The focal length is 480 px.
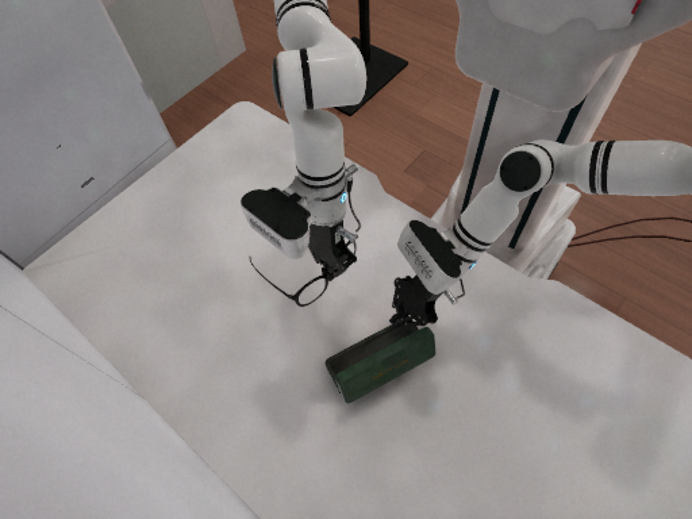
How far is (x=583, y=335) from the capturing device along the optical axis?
799 millimetres

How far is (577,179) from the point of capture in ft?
1.774

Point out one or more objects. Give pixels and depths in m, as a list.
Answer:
- black glasses (302, 295): 0.729 m
- green glasses case (383, 360): 0.698 m

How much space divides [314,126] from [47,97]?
59.1cm

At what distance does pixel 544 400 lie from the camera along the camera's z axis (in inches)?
29.49

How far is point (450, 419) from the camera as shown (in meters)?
0.743

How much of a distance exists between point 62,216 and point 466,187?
90.4 cm

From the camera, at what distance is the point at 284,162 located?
1033mm

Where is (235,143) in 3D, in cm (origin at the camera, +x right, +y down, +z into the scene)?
(-24.5, -25.7, 107.1)

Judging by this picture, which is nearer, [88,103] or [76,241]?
[88,103]

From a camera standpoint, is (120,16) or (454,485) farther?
(120,16)

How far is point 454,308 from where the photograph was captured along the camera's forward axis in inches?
32.95

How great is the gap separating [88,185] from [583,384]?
0.984m

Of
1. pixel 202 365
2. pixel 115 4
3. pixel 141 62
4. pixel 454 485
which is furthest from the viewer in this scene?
pixel 141 62

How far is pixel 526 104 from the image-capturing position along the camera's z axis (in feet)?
2.961

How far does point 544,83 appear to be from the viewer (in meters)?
0.668

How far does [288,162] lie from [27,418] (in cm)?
81.5

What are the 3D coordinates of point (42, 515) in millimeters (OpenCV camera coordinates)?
(-123, 104, 195)
